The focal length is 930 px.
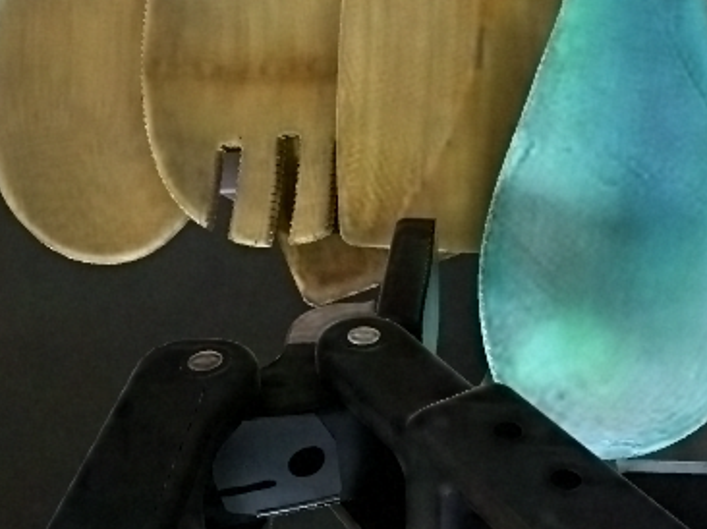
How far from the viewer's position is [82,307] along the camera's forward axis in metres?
0.41

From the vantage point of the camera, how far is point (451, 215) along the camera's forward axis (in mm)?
182

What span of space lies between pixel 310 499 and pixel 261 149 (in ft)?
0.33

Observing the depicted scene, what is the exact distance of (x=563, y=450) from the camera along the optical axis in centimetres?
8.8

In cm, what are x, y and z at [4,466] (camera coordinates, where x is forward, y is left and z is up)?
(46.1, 15.8, -9.4)

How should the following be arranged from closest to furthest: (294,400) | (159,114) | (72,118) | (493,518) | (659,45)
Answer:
(493,518) → (294,400) → (659,45) → (159,114) → (72,118)

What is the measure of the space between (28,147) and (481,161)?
10.9cm

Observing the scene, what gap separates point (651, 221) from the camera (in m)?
0.16

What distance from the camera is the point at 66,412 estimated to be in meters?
0.43

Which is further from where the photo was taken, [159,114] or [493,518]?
[159,114]

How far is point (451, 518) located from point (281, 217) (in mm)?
118

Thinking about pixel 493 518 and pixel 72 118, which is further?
pixel 72 118

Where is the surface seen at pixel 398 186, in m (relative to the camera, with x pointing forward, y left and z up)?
(0.182, -0.009, 0.015)

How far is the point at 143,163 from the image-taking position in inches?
8.70

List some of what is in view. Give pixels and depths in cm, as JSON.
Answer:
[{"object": "teal utensil", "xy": [682, 269], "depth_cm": 16.5}]

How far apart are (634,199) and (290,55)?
0.08 m

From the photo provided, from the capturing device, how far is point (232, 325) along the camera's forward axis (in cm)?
38.7

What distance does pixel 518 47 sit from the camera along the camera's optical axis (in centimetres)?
18.3
